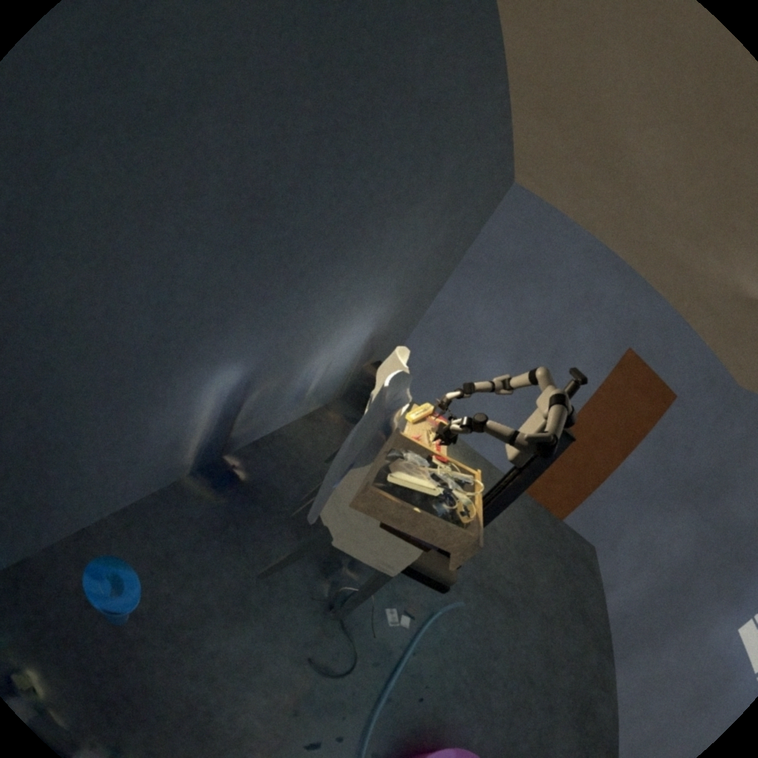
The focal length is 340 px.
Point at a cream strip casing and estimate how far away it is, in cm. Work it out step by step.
Pixel: (422, 487)
Endpoints: (388, 474), (440, 492)
Span in the image = sqrt((440 - 388)^2 + (492 - 474)^2) = 55 px
Physical span ≈ 18.6 cm
Depth = focal length * physical span / span in the image = 340 * 18.6 / 55 = 115.0 cm
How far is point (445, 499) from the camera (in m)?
1.21
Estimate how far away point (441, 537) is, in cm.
108.0
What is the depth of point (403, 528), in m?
1.08
